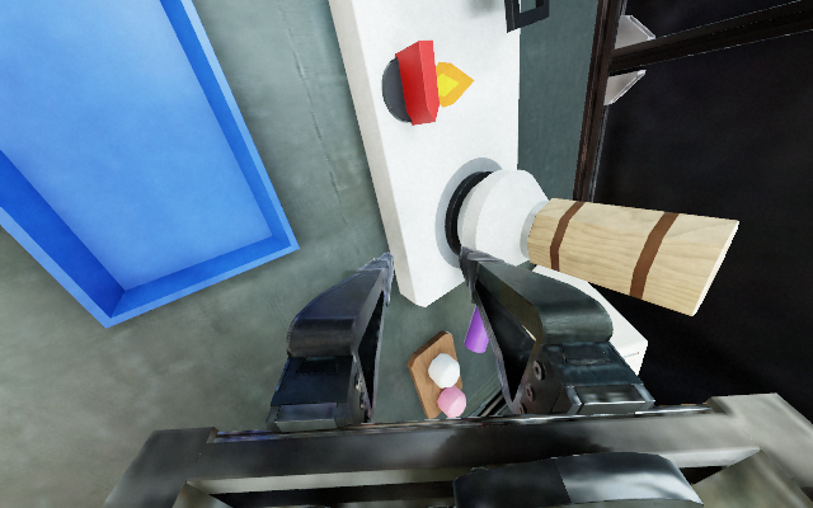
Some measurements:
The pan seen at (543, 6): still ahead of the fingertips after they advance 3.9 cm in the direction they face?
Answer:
Yep.
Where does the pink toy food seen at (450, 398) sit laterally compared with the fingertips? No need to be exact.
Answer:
Right by 4 cm.
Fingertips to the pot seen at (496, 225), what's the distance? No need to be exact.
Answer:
5 cm.
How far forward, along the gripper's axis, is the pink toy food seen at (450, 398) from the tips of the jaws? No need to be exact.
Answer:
1 cm.
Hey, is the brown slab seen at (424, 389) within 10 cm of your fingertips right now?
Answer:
Nope.
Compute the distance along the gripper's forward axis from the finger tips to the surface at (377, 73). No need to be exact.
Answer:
4 cm.
